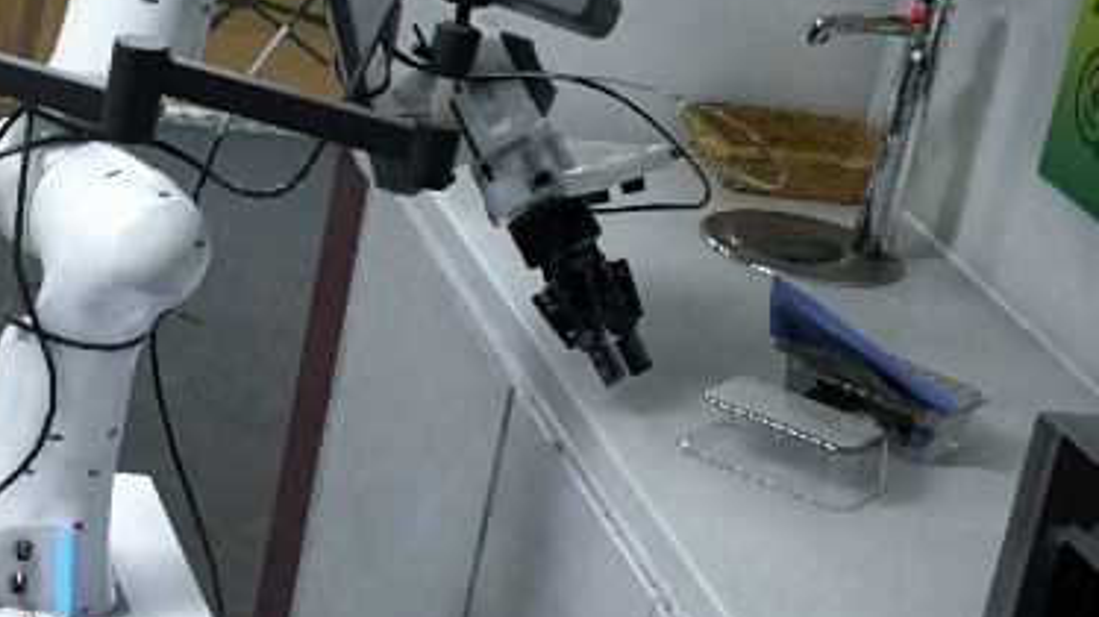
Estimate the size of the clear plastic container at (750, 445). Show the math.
Actual span ≈ 17.2 cm
Edge pixels: (696, 407), (884, 480)
Span in pixels = √((884 - 696)² + (480 - 407)²) = 202 px
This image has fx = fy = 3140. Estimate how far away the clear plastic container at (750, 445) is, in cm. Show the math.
Depth = focal length · actual span / span in pixels = 3140 · 17.2 / 202 = 267.4 cm
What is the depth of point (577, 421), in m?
2.83
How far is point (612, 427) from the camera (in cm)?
278.8
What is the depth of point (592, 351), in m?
2.79
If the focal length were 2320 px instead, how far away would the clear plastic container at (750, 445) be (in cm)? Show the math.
Depth = focal length · actual span / span in pixels = 2320 · 17.2 / 202 = 197.5 cm
